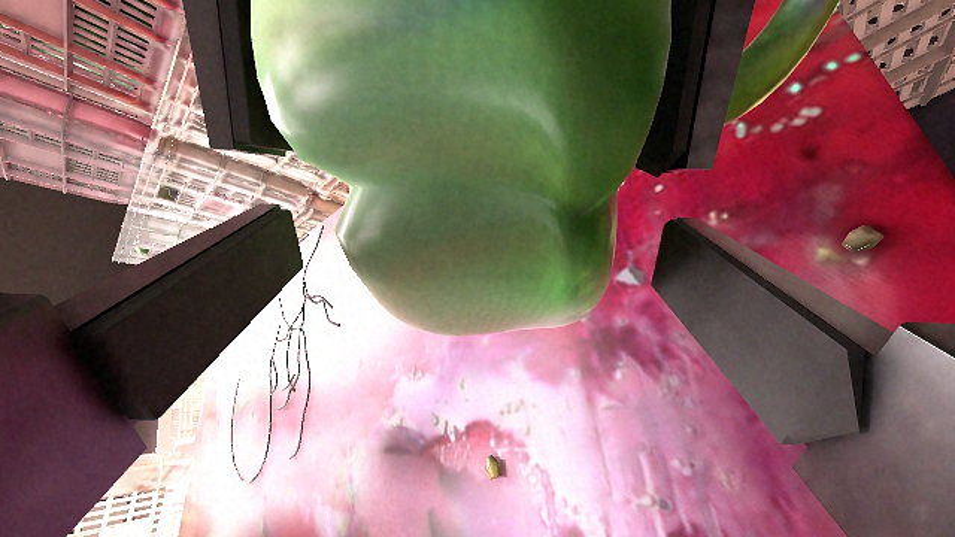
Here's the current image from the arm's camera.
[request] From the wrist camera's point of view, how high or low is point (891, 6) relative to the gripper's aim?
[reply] up by 8.4 centimetres
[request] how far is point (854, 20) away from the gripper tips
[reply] approx. 42.3 centimetres
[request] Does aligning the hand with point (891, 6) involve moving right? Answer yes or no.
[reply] yes
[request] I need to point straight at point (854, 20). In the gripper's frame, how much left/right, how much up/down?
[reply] right by 30.6 centimetres, up by 7.6 centimetres
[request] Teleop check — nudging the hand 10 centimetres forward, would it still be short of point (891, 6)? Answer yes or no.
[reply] yes
